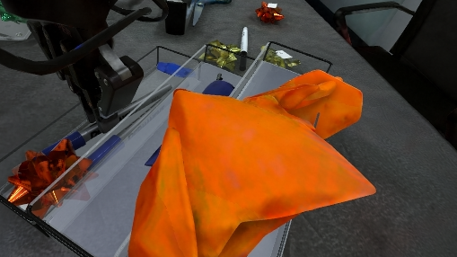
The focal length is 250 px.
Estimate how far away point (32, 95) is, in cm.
31.4
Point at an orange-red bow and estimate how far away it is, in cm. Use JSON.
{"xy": [267, 14], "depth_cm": 51.1}
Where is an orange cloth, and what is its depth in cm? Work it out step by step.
Location: (204, 193)
Edge pixels: (190, 90), (279, 227)
Size in pixels = sqrt((279 - 190)**2 + (227 - 90)**2) = 163 px
Real size ~ 8.5 cm
Depth = focal length * real size / size in pixels = 250 * 8.5 / 163 = 13.0 cm
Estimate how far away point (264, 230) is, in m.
0.117
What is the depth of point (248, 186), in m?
0.117
